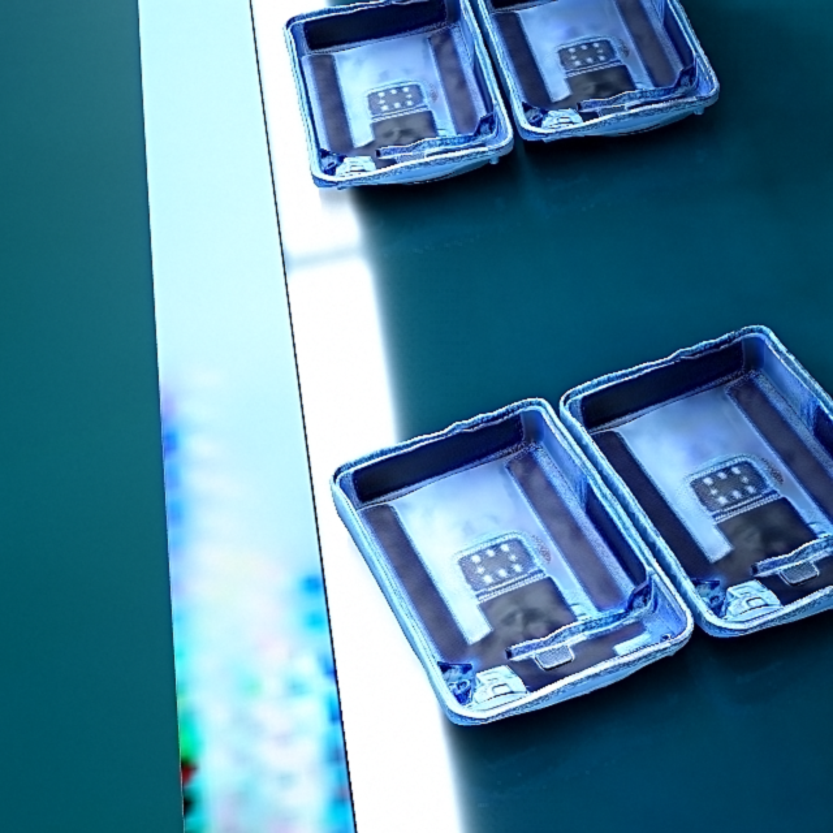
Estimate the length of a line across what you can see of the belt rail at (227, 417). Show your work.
Real span ≈ 4.1 cm
Edges: (161, 421), (303, 413)
Apparent span = √((303 − 161)² + (421 − 413)²) = 142 px
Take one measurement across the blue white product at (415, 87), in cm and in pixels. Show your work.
Real span ≈ 6.4 cm
Edges: (299, 110), (493, 72)
Apparent span = √((493 − 299)² + (110 − 72)²) = 198 px
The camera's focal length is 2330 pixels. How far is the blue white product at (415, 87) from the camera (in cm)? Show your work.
Distance from the camera = focal length × real span / apparent span = 2330 × 6.4 / 198 = 75.3 cm
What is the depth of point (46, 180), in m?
0.773
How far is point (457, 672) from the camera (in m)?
0.576
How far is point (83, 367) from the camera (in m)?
0.696
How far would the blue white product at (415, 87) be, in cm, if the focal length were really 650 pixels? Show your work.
Distance from the camera = focal length × real span / apparent span = 650 × 6.4 / 198 = 21.0 cm
